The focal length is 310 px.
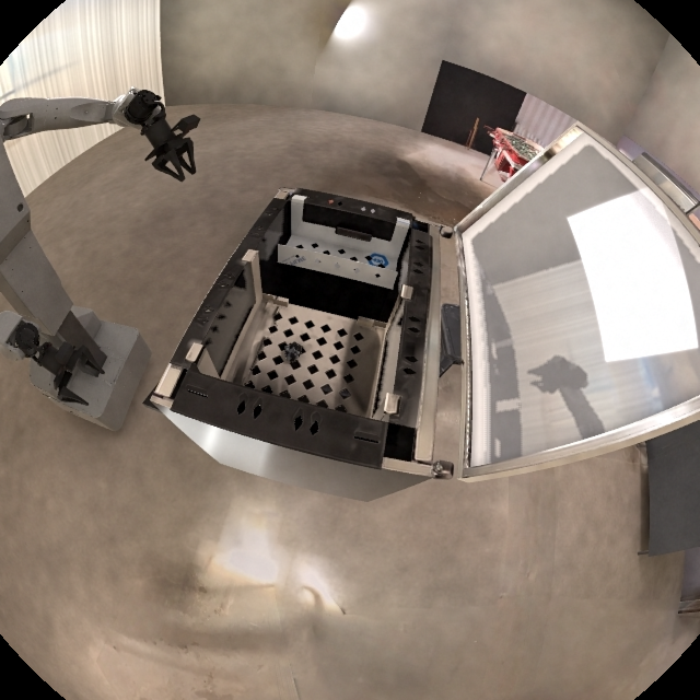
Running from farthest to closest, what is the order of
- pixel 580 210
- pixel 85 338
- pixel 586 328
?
pixel 85 338
pixel 580 210
pixel 586 328

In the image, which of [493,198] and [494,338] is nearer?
[494,338]

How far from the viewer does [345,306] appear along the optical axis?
79.5 cm

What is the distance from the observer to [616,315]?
23.7 centimetres

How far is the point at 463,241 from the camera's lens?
0.58m

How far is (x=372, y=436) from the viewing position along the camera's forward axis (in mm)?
338

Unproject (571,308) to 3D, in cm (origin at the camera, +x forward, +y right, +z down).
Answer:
(29.6, 25.8, -4.8)

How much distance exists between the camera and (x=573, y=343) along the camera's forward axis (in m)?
0.28

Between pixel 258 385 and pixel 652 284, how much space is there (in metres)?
0.53

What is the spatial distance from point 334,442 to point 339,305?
514 millimetres

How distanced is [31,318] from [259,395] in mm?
1166

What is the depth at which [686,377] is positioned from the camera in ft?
0.49

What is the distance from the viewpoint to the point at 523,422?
302mm

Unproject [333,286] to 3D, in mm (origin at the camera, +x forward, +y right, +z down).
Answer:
(740, -41, -155)

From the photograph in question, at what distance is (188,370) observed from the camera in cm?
34.4

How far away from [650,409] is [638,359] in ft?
0.17

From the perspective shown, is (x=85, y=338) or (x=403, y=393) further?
(x=85, y=338)
